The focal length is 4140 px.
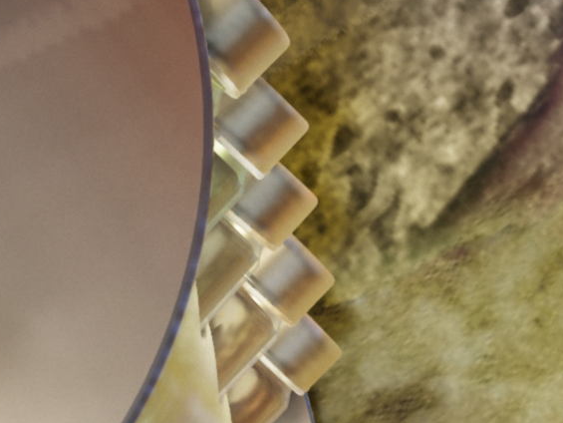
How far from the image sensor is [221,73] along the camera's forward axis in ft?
2.223

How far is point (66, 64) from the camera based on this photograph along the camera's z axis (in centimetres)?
64.1

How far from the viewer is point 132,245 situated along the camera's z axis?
63.6 centimetres

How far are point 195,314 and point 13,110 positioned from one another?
144mm

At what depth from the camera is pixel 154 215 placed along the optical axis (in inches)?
25.08

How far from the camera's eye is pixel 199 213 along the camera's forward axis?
0.638m

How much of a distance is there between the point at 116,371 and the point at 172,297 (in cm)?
1.4

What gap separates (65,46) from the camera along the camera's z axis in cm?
64.2

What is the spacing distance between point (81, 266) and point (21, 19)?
0.133ft

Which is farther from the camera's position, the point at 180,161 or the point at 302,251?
the point at 302,251

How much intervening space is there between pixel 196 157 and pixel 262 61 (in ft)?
0.156

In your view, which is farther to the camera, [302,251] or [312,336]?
[312,336]

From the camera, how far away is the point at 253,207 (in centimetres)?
78.3

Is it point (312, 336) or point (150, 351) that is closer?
point (150, 351)

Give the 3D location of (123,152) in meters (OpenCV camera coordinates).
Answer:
(-0.024, -0.009, 0.639)

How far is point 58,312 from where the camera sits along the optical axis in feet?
2.073

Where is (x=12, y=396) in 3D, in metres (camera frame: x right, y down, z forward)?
(-0.041, 0.028, 0.629)

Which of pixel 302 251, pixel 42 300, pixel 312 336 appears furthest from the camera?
pixel 312 336

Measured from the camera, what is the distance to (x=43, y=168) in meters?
0.636

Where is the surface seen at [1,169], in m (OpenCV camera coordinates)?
(-0.043, -0.007, 0.636)

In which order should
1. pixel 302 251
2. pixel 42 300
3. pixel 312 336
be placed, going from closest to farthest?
pixel 42 300 → pixel 302 251 → pixel 312 336

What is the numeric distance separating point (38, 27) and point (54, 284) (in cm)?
4.1
